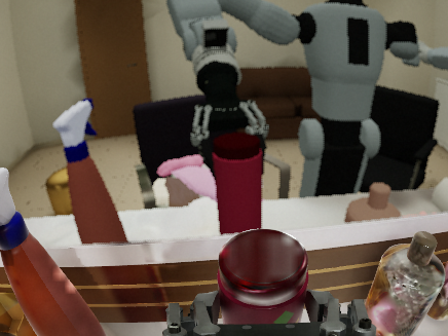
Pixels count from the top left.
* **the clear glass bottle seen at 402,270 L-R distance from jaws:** 0.15 m to the right
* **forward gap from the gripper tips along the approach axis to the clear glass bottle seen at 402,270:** 0.06 m
